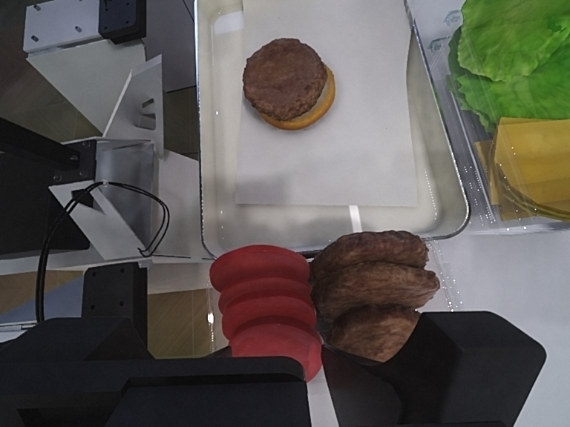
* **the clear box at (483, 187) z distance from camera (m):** 0.163
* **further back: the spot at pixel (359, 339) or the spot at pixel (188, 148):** spot at pixel (188, 148)
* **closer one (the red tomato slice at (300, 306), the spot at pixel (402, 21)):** red tomato slice at (300, 306)
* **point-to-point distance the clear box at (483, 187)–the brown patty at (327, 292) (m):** 0.154
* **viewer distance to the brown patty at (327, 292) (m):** 0.146
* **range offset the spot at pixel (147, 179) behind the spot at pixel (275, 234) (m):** 0.285
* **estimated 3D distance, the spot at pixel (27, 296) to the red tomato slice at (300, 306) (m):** 1.857
